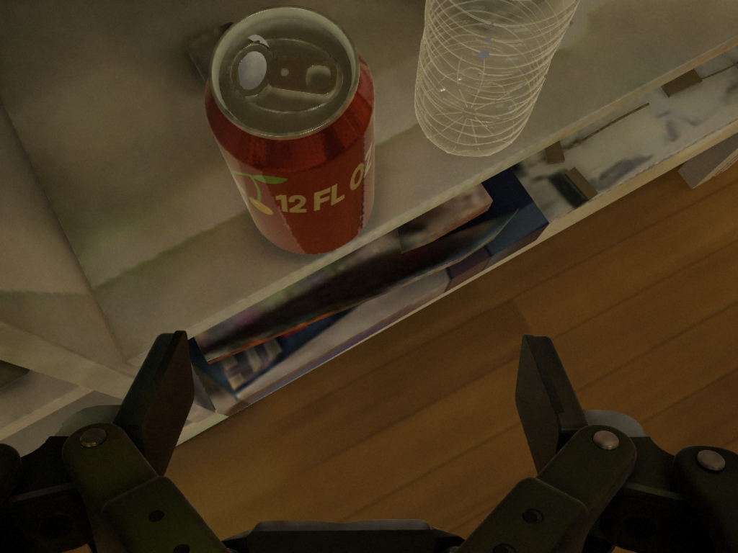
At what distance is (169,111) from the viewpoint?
0.375m

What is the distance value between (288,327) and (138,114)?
0.163 m

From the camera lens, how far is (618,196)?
0.609m

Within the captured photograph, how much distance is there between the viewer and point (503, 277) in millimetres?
725

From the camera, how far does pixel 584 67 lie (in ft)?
1.251

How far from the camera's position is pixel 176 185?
362mm

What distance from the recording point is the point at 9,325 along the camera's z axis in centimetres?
22.6

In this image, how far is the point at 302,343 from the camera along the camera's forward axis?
481 millimetres

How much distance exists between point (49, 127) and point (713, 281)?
651mm

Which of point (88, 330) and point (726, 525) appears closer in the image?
point (726, 525)

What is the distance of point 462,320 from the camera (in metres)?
0.712

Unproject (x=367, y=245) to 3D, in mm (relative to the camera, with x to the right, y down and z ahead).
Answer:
(-1, -21, 465)

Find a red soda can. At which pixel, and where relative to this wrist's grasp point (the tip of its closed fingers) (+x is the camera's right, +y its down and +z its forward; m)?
[322, 196], offset (-0.015, -0.049, 0.087)

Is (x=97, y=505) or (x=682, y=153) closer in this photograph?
(x=97, y=505)

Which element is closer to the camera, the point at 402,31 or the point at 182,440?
the point at 402,31

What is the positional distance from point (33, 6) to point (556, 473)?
404 millimetres

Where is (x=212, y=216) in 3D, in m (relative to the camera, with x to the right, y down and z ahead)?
(-0.083, -0.032, 0.357)

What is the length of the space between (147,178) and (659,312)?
0.556 metres
